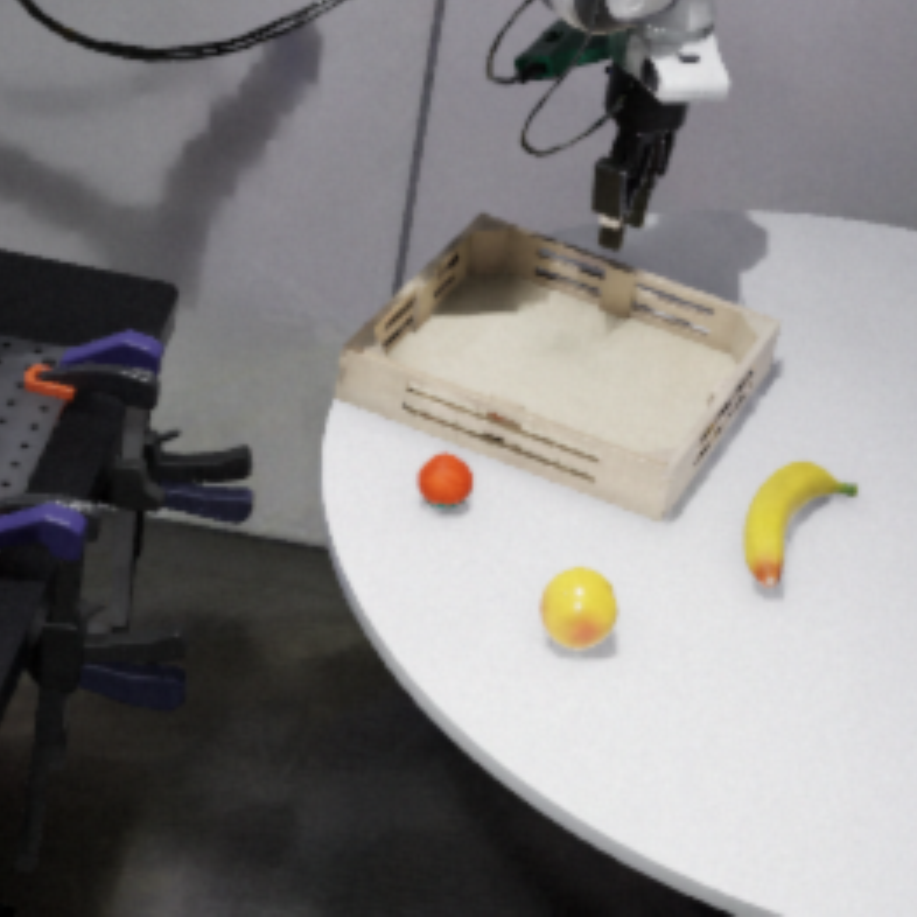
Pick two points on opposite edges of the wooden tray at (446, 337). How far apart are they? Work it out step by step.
Actual span ≈ 31.3 cm
Edge pixels: (392, 298), (731, 425)
Span in the image = √((731 - 392)² + (425 - 298)²) = 362 px
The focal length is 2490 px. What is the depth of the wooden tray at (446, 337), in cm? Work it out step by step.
Depth = focal length · actual span / span in the image = 2490 · 31.3 / 362 = 215.3 cm
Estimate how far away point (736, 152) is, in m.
2.794
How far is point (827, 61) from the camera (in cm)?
273.3
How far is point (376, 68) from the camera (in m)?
2.769
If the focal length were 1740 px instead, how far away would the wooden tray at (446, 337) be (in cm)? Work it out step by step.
Depth = focal length · actual span / span in the image = 1740 · 31.3 / 362 = 150.4 cm
